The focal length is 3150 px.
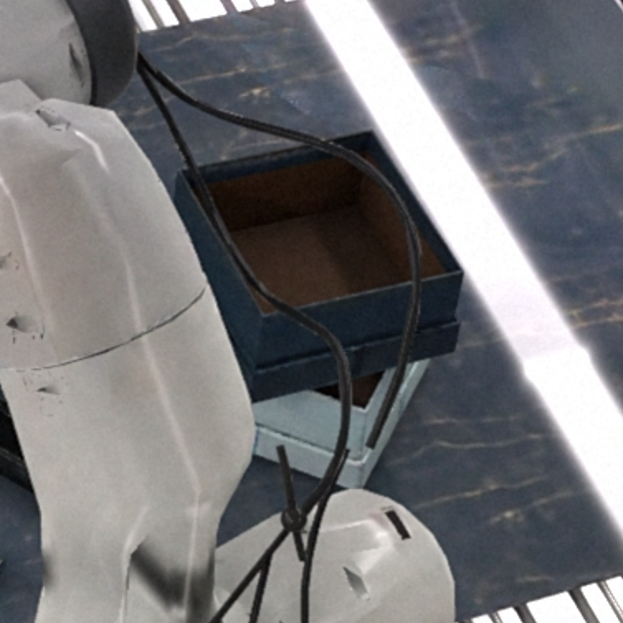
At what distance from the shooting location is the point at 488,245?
228.8 cm

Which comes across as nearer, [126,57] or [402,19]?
[126,57]

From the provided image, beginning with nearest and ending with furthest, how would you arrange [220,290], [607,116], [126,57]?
[126,57] < [220,290] < [607,116]

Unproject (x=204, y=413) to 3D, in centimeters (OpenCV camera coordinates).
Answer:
(-5.0, 4.8, 148.0)

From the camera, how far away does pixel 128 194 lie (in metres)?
1.459

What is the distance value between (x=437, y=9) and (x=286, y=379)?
0.517m

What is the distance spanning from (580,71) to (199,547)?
1.022 meters

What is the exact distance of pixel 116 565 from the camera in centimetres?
148.5

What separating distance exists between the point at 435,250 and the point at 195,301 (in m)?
0.614

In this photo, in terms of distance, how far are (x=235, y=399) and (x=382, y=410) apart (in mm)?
72

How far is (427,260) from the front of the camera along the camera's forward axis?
209.6cm

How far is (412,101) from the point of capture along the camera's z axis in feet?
7.837

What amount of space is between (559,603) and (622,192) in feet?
1.302

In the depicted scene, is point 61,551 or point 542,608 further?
point 542,608

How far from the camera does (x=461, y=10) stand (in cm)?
246.6

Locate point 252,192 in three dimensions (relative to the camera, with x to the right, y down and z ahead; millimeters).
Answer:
(-40, -80, 2129)

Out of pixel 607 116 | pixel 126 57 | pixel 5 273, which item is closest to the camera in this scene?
pixel 5 273

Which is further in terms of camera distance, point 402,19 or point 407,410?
point 402,19

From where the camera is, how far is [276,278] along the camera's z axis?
2123 millimetres

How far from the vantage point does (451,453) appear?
7.039 feet

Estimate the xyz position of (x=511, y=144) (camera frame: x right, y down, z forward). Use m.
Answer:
(0.150, -0.125, 2.365)

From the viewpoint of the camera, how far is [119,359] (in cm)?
145.8

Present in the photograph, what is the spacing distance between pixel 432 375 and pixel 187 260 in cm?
72.6
